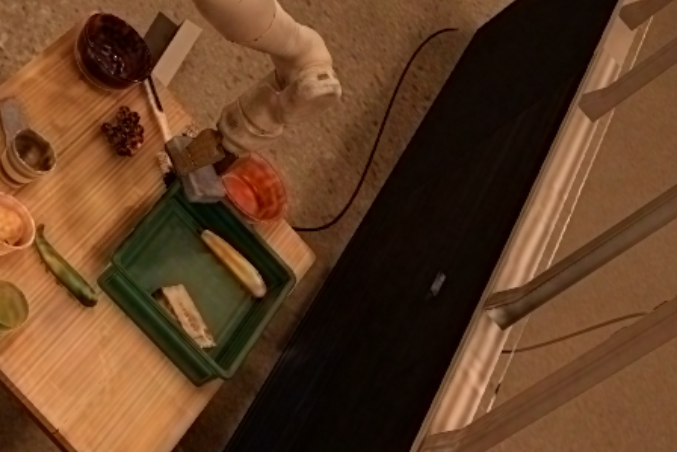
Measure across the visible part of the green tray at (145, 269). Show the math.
Actual span ≈ 26.9 cm
Opposite edges: (139, 221), (257, 339)
Span in pixels = √((257 − 139)² + (339 − 221)²) = 167 px
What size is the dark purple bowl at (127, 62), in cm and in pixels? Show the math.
Actual span ≈ 13.4 cm
Opposite edges: (83, 25), (140, 82)
Span in pixels = √((140 − 83)² + (82 − 25)²) = 81 px
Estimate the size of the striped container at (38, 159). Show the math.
Actual span ≈ 9.2 cm
Opposite edges: (11, 187), (43, 137)
Span in pixels = √((43 − 11)² + (187 − 137)²) = 59 px
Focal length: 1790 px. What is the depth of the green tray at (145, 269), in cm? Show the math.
Depth = focal length × actual span ÷ span in pixels = 1790 × 26.9 ÷ 167 = 288.3 cm
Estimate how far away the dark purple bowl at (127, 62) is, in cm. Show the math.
Depth = focal length × actual span ÷ span in pixels = 1790 × 13.4 ÷ 81 = 296.1 cm
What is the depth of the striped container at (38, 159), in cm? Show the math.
Depth = focal length × actual span ÷ span in pixels = 1790 × 9.2 ÷ 59 = 279.1 cm
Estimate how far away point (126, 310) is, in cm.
278.5
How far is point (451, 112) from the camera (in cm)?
444.9
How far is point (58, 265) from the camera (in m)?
2.715
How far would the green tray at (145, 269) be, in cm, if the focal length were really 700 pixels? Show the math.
Depth = focal length × actual span ÷ span in pixels = 700 × 26.9 ÷ 167 = 112.8 cm
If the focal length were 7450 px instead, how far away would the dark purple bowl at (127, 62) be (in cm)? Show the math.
Depth = focal length × actual span ÷ span in pixels = 7450 × 13.4 ÷ 81 = 1232.5 cm
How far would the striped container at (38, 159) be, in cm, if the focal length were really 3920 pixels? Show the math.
Depth = focal length × actual span ÷ span in pixels = 3920 × 9.2 ÷ 59 = 611.3 cm
